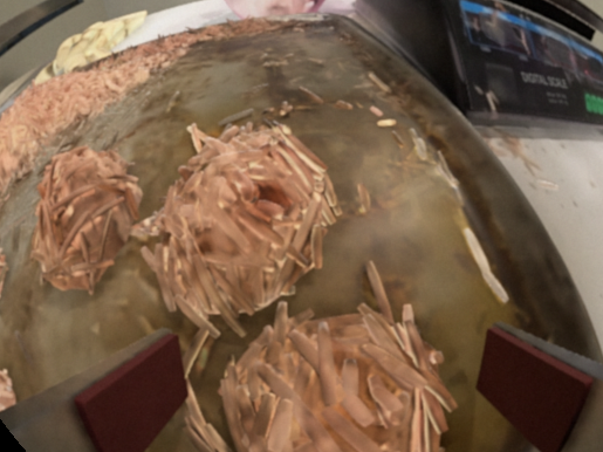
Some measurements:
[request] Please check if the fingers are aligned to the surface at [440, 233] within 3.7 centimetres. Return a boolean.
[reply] False
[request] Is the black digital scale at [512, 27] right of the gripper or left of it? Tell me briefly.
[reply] My answer: right.
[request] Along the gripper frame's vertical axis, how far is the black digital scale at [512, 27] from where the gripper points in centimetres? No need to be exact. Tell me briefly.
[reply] Roughly 19 centimetres up.
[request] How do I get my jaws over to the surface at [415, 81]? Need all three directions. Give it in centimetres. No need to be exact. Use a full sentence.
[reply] Shift 6 centimetres to the right, 14 centimetres up and 10 centimetres forward.
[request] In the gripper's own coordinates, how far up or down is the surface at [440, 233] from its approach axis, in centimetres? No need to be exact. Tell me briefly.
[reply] Move 4 centimetres up.
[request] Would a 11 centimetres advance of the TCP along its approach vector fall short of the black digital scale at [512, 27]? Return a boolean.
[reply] False
